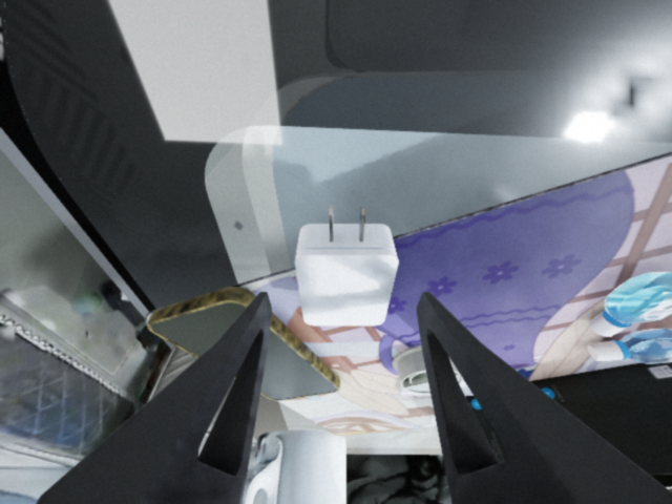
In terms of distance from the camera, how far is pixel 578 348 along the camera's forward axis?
0.665 ft

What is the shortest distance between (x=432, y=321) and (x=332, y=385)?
167 millimetres

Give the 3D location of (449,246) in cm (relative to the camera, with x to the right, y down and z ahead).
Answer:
(5.9, -0.3, 12.9)

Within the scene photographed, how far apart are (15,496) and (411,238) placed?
53.52 inches

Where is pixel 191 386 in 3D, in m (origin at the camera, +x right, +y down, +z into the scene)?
(-0.037, 0.035, 0.064)

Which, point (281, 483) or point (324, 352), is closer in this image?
point (324, 352)

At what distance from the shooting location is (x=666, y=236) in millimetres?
125

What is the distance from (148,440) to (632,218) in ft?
0.655

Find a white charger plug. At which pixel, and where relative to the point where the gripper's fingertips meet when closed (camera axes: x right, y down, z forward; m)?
(347, 277), offset (0.001, -0.010, -0.004)

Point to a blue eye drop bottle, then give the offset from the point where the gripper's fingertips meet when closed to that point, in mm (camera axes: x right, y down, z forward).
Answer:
(629, 307), offset (162, 9, 25)

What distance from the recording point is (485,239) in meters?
0.126

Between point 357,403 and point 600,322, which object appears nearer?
point 600,322

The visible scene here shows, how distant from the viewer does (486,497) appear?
0.068 m

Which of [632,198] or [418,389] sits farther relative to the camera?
[418,389]

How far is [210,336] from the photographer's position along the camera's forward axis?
17.0 cm

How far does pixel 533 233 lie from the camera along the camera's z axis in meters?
0.123

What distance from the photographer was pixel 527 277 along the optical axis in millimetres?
145

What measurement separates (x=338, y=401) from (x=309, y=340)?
14.5cm

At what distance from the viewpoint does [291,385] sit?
229 mm
